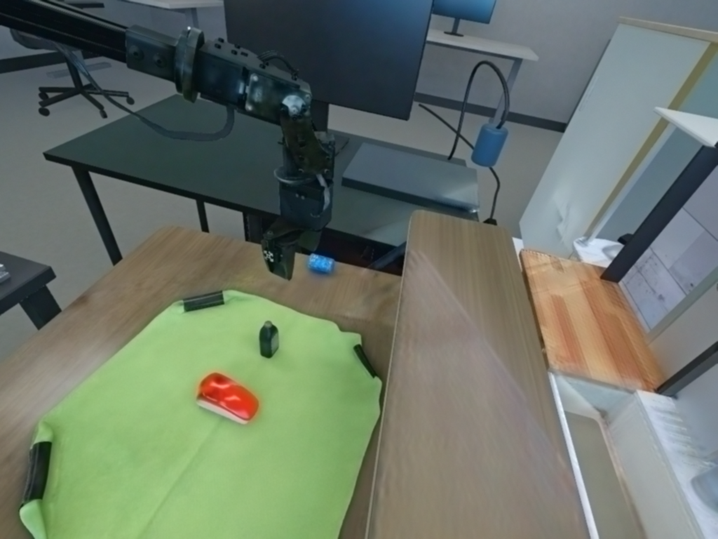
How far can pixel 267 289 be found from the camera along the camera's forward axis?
0.485 metres

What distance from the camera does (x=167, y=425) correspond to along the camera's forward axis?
1.082ft

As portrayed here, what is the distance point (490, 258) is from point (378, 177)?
1.933 ft

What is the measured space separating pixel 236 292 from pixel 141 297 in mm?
117

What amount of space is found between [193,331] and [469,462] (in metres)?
0.333

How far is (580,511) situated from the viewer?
20.5 centimetres

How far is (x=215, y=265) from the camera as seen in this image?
50.7 cm

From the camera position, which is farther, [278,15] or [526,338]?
[278,15]

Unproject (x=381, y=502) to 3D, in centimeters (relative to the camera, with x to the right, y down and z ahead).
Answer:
(1.3, 13.1, 19.6)

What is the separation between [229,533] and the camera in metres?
0.275

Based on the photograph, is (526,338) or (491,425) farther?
(526,338)

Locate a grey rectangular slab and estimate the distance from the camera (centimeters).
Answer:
(406, 184), 91.7 centimeters

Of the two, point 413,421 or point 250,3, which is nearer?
point 413,421

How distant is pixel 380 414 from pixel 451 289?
15.2 cm

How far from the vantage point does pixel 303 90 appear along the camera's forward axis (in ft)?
0.881

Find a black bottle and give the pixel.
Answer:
(268, 346)

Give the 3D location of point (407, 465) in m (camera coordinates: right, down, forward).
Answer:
(0.029, 0.119, 0.212)

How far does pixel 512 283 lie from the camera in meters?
0.361

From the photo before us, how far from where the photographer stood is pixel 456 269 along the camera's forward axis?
36.8cm
